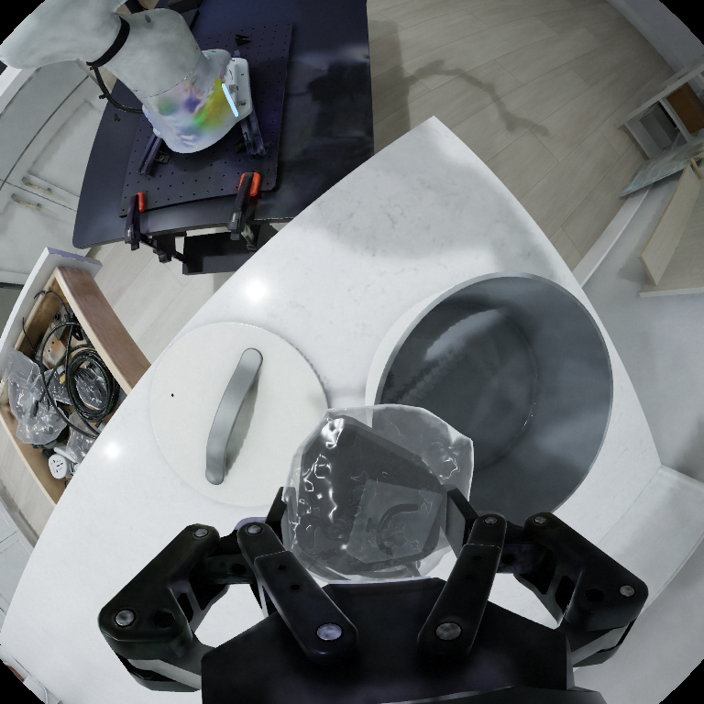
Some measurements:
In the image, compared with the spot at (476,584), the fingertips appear higher.
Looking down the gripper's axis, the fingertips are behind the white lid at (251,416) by 15.7 cm.
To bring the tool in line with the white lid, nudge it left.
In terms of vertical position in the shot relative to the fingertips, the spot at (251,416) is further up.
